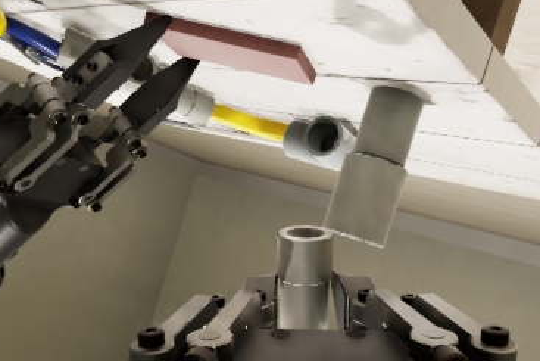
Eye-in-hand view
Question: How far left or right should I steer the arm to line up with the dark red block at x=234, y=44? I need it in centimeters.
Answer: left 3

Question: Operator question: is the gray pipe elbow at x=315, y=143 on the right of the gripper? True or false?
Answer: true

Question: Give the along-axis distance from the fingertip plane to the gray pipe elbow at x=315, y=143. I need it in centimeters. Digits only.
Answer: 18

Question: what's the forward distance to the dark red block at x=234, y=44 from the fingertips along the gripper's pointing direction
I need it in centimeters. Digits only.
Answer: 5

